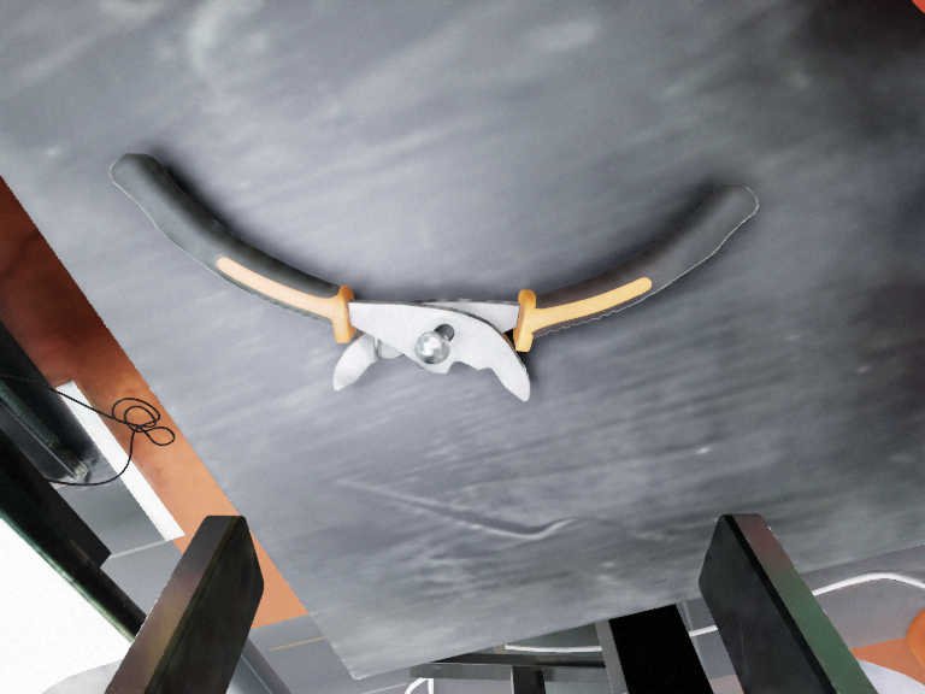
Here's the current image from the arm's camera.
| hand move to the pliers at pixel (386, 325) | Left by 3 cm / up by 0 cm / forward by 8 cm. |
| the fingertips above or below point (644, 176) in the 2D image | Below. |
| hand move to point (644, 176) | Right by 6 cm / up by 5 cm / forward by 9 cm. |
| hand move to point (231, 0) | Left by 7 cm / up by 10 cm / forward by 10 cm. |
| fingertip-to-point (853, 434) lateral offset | Right by 16 cm. |
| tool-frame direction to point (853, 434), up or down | Down. |
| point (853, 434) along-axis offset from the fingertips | 8 cm. |
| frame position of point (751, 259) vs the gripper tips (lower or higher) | Higher. |
